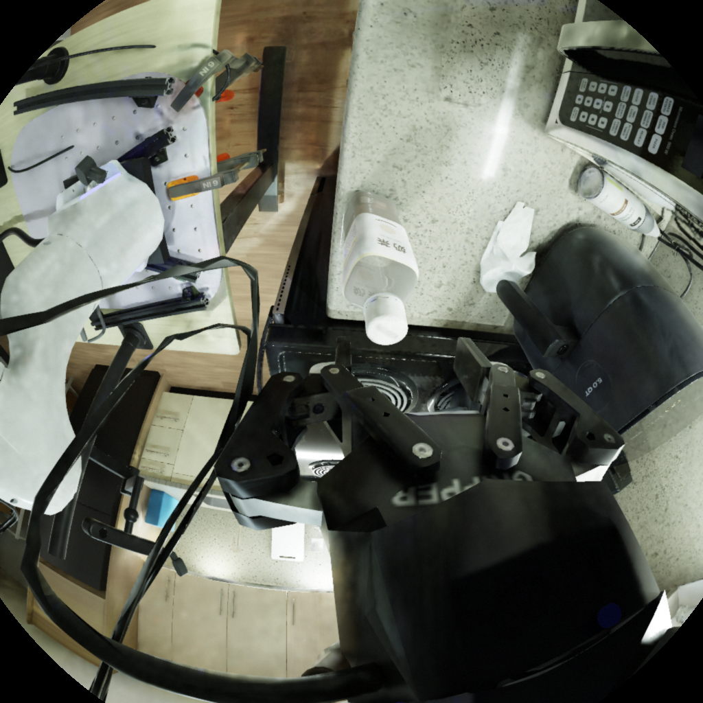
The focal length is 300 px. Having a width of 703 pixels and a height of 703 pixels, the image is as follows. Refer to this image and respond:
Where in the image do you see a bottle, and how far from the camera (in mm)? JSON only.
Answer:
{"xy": [369, 238], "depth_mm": 235}

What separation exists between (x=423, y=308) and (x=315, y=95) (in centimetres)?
95.2

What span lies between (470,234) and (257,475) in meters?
0.41

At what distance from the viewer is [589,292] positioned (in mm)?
286

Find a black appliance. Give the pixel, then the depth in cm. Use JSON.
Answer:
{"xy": [579, 283], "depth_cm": 30.2}

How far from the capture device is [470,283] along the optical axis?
43.3cm

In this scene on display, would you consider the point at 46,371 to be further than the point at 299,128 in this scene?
No

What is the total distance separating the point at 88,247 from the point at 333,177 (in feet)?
3.39

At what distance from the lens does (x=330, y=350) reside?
456 mm

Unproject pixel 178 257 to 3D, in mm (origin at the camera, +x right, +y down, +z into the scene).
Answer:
(-292, -158, 422)

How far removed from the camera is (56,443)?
0.16 meters

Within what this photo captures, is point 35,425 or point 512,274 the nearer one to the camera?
point 35,425

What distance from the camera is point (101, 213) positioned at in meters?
0.23

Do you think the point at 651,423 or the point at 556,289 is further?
the point at 556,289

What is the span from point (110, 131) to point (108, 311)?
0.40 meters

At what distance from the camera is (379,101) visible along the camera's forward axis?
241 mm

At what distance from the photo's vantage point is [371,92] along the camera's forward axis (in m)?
0.23

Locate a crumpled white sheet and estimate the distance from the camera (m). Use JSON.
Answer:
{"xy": [519, 223], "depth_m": 0.338}

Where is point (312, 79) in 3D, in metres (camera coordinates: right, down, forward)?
(-0.139, -0.978, 0.738)

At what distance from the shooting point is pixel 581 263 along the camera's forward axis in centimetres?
30.0
